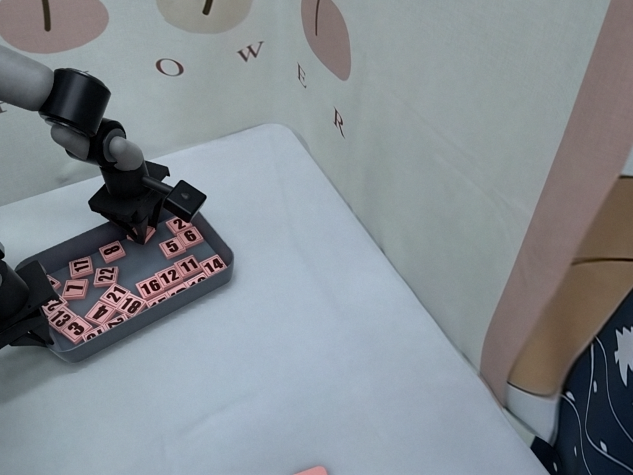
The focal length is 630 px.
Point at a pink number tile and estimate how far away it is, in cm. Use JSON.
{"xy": [73, 326], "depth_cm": 82.4}
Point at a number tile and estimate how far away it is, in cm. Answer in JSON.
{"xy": [174, 279], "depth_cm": 87.5}
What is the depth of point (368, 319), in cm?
83.5
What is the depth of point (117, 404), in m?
0.76
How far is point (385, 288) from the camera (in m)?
0.87
